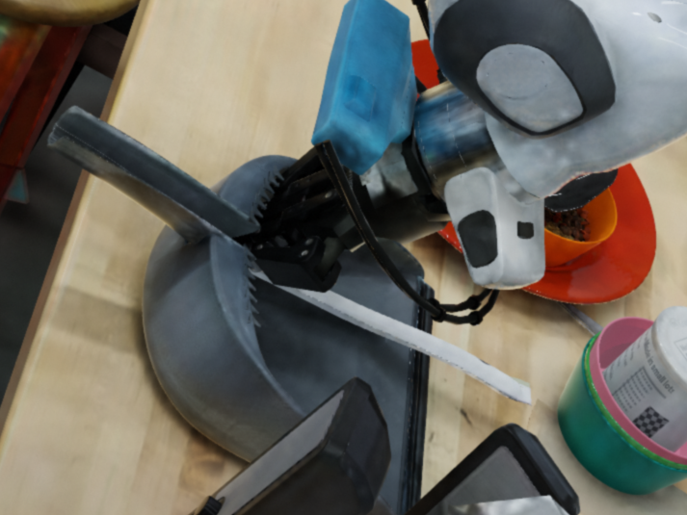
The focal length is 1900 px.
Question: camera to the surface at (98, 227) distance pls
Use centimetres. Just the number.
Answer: 121.5

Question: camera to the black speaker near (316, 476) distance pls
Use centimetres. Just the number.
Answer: 96.2

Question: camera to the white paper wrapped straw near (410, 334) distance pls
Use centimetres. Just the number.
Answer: 125.0

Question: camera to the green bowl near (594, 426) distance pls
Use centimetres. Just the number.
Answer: 128.1

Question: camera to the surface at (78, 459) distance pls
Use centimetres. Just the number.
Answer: 109.0

